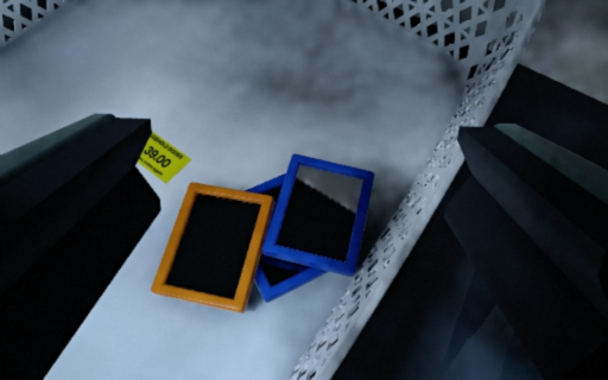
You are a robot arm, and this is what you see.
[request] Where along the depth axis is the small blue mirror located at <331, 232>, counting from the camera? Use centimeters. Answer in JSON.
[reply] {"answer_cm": 20}
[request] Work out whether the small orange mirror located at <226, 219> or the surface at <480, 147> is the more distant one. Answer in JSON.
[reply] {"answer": "small orange mirror located at <226, 219>"}
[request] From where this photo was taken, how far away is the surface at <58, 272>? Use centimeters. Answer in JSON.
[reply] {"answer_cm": 6}
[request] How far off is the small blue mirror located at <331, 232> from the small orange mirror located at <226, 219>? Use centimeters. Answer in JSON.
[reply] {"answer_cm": 5}
